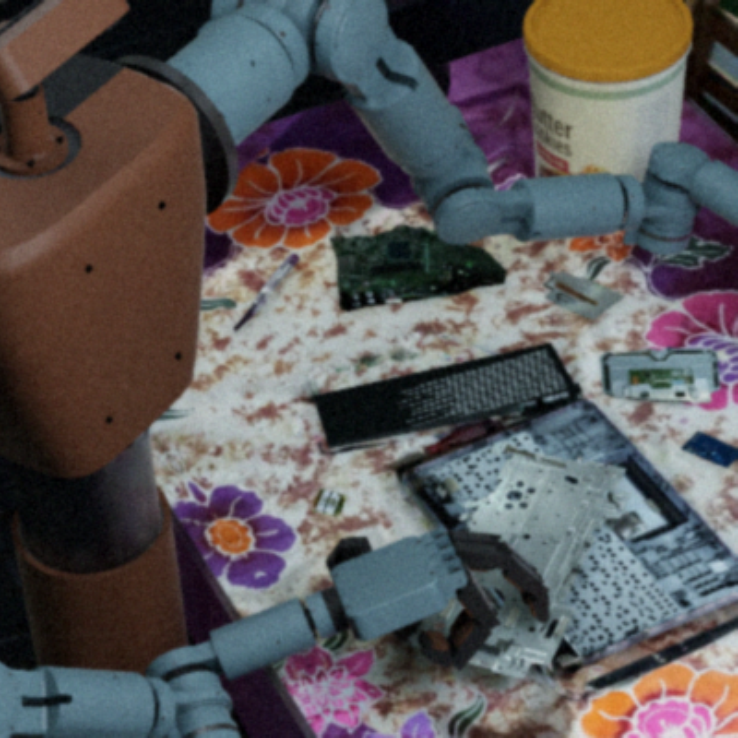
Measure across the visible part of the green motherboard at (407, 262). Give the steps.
True size ≈ 16.7 cm
Endpoints: (337, 273), (487, 251)
Size in pixels = √((487 − 337)² + (273 − 251)²) = 152 px
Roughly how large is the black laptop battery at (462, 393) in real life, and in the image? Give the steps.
True size ≈ 26.2 cm
Endpoints: (321, 425), (566, 370)
Size in pixels = √((566 − 321)² + (425 − 370)²) = 251 px
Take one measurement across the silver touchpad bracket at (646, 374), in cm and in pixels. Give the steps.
True size ≈ 12.1 cm
Endpoints: (601, 374), (719, 374)
Size in pixels = 719 − 601 = 118 px
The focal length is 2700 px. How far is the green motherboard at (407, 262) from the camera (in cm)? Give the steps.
Depth = focal length × true size ÷ size in pixels = 2700 × 16.7 ÷ 152 = 296.6 cm
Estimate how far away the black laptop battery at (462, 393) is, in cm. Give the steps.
Depth = focal length × true size ÷ size in pixels = 2700 × 26.2 ÷ 251 = 281.8 cm
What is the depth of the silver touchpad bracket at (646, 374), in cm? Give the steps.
Depth = focal length × true size ÷ size in pixels = 2700 × 12.1 ÷ 118 = 276.9 cm
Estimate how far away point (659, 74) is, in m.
2.87
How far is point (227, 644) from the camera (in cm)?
244.1
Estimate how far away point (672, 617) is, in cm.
253.6
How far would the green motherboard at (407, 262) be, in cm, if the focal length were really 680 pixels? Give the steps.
Depth = focal length × true size ÷ size in pixels = 680 × 16.7 ÷ 152 = 74.7 cm
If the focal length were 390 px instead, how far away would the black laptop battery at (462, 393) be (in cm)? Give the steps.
Depth = focal length × true size ÷ size in pixels = 390 × 26.2 ÷ 251 = 40.7 cm
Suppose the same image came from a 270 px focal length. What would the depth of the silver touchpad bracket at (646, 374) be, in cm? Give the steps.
Depth = focal length × true size ÷ size in pixels = 270 × 12.1 ÷ 118 = 27.7 cm
